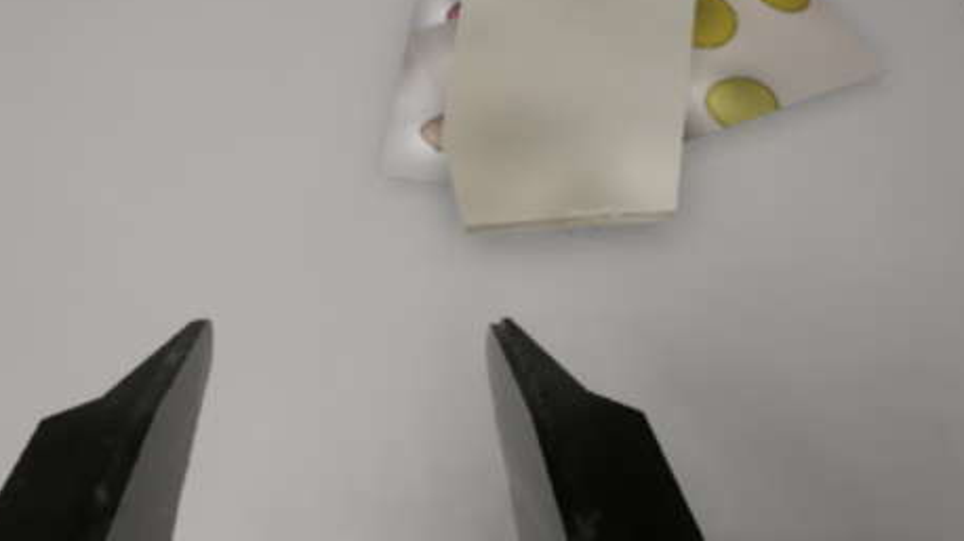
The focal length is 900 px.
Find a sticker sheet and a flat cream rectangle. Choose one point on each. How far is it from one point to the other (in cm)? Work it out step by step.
Sticker sheet: at (415, 131), depth ≈ 28.1 cm
Flat cream rectangle: at (552, 49), depth ≈ 28.4 cm
Difference in the image plane ≈ 5.1 cm
Depth difference = 28.4 - 28.1 = 0.3 cm
Distance = √(difference in the image plane² + depth difference²) = √(5.1² + 0.3²) = 5.1 cm
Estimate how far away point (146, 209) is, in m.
0.28
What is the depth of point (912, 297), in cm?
24.8
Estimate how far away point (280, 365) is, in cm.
24.6
